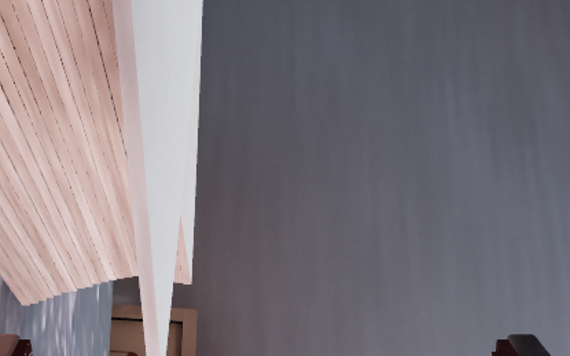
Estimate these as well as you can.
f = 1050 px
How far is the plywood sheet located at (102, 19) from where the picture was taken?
About 0.27 m.
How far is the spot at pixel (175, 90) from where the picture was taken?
About 0.29 m.
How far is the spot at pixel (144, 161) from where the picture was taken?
About 0.22 m.
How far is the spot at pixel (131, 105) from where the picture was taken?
About 0.20 m.
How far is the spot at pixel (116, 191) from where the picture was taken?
About 0.38 m.
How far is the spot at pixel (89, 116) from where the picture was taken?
About 0.32 m.
